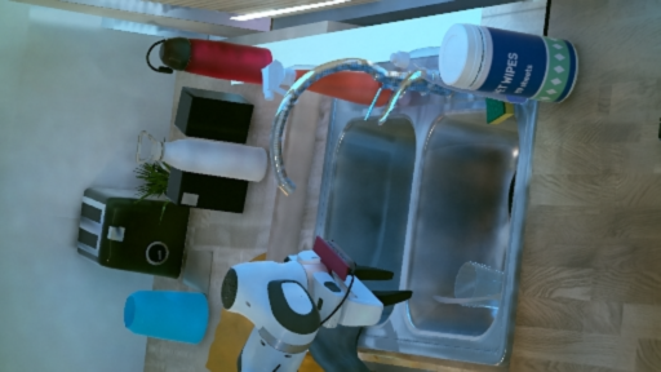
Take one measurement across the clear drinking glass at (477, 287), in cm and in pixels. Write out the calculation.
Physical size ≈ 7.6 cm
Edges: (475, 307), (481, 264)
Size in pixels = √((481 − 475)² + (307 − 264)²) = 43 px
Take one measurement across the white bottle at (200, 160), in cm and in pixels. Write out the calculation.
Physical size ≈ 6.8 cm
Edges: (199, 172), (204, 140)
Size in pixels = √((204 − 199)² + (172 − 140)²) = 32 px
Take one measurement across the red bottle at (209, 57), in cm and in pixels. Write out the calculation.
Physical size ≈ 7.6 cm
Edges: (207, 76), (211, 40)
Size in pixels = √((211 − 207)² + (76 − 40)²) = 36 px
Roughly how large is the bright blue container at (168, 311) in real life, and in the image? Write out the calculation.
Physical size ≈ 18.8 cm
Edges: (123, 314), (207, 318)
Size in pixels = √((207 − 123)² + (318 − 314)²) = 84 px
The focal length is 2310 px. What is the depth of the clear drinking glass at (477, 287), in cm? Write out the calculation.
Distance from the camera = focal length × physical size / size in pixels = 2310 × 7.6 / 43 = 408.3 cm
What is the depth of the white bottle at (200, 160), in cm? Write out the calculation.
Distance from the camera = focal length × physical size / size in pixels = 2310 × 6.8 / 32 = 490.9 cm
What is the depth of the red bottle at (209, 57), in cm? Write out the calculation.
Distance from the camera = focal length × physical size / size in pixels = 2310 × 7.6 / 36 = 487.7 cm
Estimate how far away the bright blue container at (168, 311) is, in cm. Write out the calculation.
Distance from the camera = focal length × physical size / size in pixels = 2310 × 18.8 / 84 = 517.0 cm
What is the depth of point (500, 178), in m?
4.25
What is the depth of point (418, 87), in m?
4.08
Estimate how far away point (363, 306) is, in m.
3.82
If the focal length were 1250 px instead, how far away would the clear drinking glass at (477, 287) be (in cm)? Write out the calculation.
Distance from the camera = focal length × physical size / size in pixels = 1250 × 7.6 / 43 = 220.9 cm
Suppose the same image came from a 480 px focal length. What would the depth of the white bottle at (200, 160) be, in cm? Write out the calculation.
Distance from the camera = focal length × physical size / size in pixels = 480 × 6.8 / 32 = 102.0 cm
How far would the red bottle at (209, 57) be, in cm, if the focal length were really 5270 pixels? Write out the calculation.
Distance from the camera = focal length × physical size / size in pixels = 5270 × 7.6 / 36 = 1112.6 cm
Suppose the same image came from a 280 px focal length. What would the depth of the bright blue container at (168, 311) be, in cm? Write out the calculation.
Distance from the camera = focal length × physical size / size in pixels = 280 × 18.8 / 84 = 62.7 cm
